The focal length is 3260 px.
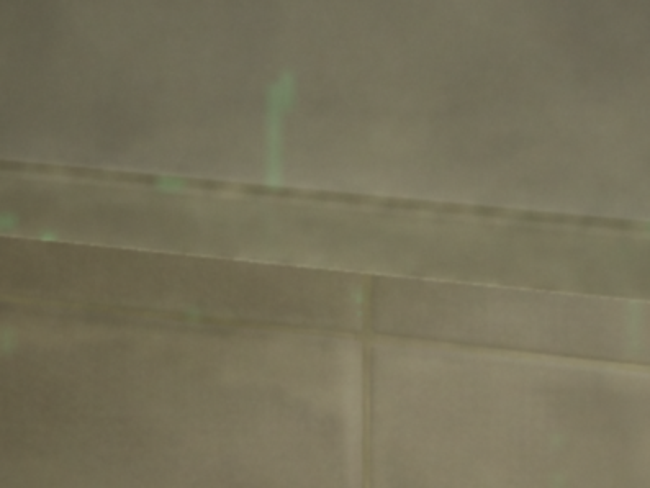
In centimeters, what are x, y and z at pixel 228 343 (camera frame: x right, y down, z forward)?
(-2.4, 2.5, 81.6)

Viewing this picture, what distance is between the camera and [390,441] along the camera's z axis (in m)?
0.809

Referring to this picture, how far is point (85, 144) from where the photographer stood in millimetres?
470

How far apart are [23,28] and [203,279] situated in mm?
347

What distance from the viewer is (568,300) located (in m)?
0.783

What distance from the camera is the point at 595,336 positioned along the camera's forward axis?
2.570 feet

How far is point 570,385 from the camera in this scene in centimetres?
78.9

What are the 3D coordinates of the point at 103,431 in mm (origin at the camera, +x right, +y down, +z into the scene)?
(-57, 48, 835)

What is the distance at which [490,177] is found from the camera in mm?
452

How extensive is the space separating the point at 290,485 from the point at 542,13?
0.393 metres

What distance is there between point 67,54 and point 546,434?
34.8 cm

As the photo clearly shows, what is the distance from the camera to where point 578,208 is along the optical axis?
449 millimetres

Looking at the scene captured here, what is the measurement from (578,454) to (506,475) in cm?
2.0

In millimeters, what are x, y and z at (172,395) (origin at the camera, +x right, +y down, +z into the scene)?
(-39, 38, 825)

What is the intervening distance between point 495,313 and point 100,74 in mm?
335

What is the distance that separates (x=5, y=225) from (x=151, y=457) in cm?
35.4

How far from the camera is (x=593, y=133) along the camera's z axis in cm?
44.5

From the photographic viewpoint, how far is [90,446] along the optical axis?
838 millimetres
